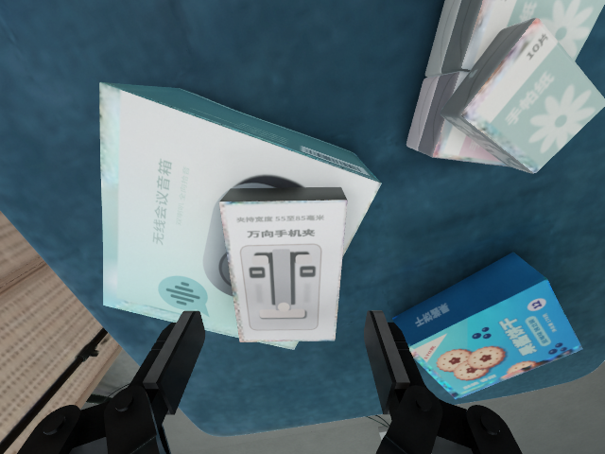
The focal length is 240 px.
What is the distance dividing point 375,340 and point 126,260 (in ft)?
0.571

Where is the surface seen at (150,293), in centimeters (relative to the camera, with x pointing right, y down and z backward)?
(-11.7, 5.1, -18.9)

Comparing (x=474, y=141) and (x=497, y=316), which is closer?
(x=474, y=141)

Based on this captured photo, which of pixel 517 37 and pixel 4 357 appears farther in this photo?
pixel 4 357

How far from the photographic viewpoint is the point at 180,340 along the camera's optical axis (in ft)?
0.347

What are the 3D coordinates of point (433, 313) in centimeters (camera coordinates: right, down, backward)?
(15.8, 10.4, -29.5)

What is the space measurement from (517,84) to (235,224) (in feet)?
0.575

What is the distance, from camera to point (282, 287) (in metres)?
0.157

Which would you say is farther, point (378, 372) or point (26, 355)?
point (26, 355)

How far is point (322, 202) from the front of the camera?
13.0 cm

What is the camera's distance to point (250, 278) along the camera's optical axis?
0.153 metres

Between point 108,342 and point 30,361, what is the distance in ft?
0.928

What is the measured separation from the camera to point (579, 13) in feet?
0.470

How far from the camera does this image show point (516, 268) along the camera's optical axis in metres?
0.267

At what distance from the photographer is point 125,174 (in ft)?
0.481

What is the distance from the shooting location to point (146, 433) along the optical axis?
75mm
